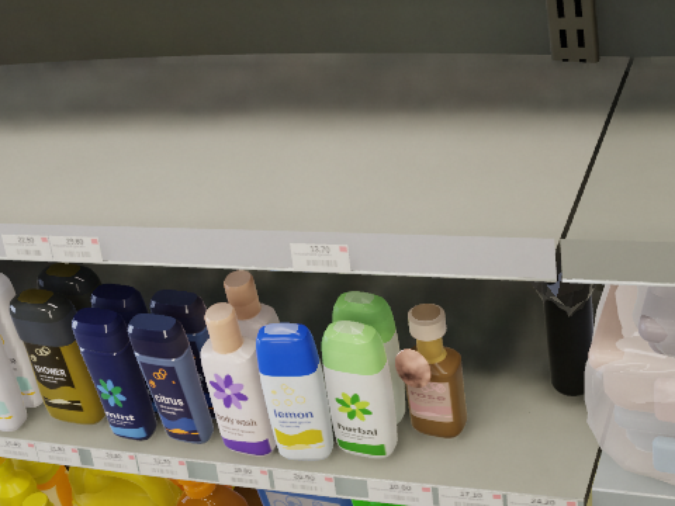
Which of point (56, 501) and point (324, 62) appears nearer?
point (324, 62)

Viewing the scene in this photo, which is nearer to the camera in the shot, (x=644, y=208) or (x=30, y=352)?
(x=644, y=208)

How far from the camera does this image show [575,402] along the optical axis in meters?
1.009

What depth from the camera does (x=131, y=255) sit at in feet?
2.858

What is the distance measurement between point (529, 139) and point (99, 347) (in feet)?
1.458

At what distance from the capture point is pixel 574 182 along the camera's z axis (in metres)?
0.826

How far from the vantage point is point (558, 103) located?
0.923m

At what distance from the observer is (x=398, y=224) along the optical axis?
2.674 feet

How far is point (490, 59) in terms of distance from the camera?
39.57 inches

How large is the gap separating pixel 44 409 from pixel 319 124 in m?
0.452

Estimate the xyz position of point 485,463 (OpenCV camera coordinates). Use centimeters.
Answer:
(13.6, 19.3, 96.6)

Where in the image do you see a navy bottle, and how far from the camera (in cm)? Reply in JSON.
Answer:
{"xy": [128, 420], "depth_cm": 104.6}

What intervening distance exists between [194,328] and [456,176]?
303 mm

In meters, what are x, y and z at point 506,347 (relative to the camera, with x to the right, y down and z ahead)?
(0.174, 0.098, 1.082)

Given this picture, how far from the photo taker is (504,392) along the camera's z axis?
3.387 feet

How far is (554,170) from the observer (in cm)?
84.2

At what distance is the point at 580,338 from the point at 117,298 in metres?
0.439

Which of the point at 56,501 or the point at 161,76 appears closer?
the point at 161,76
